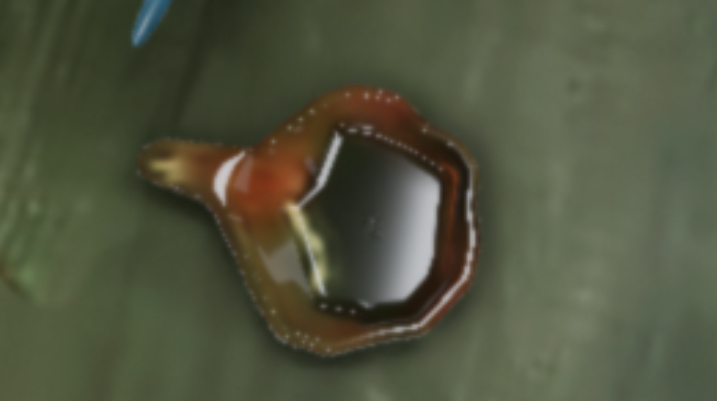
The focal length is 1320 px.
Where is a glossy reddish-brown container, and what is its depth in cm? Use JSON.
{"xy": [353, 168], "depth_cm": 39.7}
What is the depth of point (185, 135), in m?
0.422
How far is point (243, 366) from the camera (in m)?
0.396
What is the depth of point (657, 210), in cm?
39.2
